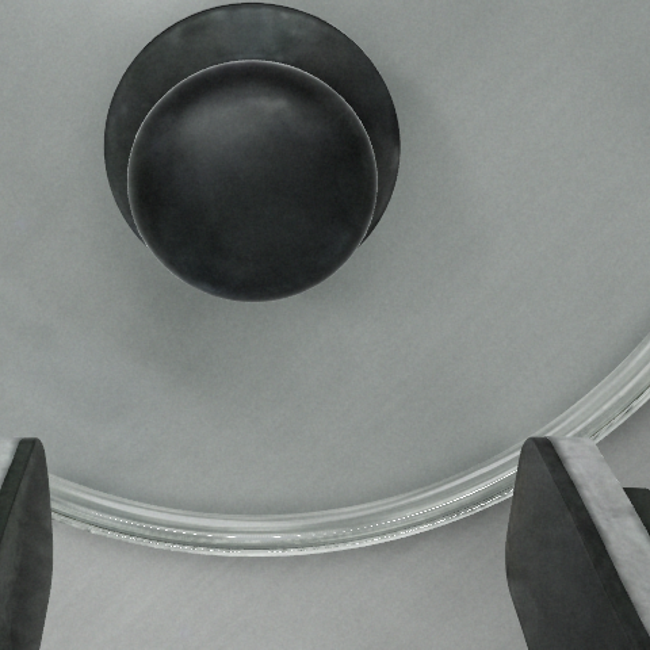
Compute the displacement from the fingertips to the point at (164, 198) in the end-effector frame. (Unit: inches) A rough figure will do.
Answer:
Left by 1in, up by 0in, forward by 3in
Project the fingertip-to-point at (610, 423) vector onto the approach axis: how long is it?
[A] 13in [B] 8in [C] 5in
Answer:
[C] 5in
Should you shift left or right to be lined up with the point at (610, 423)?
[A] right [B] left
Answer:
[A] right
